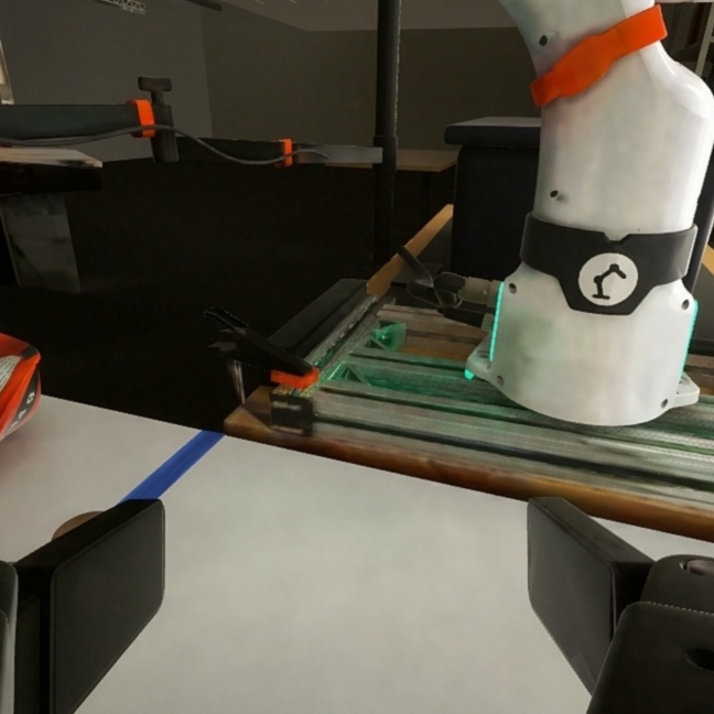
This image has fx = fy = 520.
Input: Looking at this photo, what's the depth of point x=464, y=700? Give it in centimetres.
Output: 26 centimetres
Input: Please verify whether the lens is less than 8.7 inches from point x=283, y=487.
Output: No
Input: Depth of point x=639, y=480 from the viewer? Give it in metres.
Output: 0.38 metres
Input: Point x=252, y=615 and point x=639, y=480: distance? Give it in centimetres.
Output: 28 centimetres
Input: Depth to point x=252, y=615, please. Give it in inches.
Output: 12 inches
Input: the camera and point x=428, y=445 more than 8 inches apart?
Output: Yes
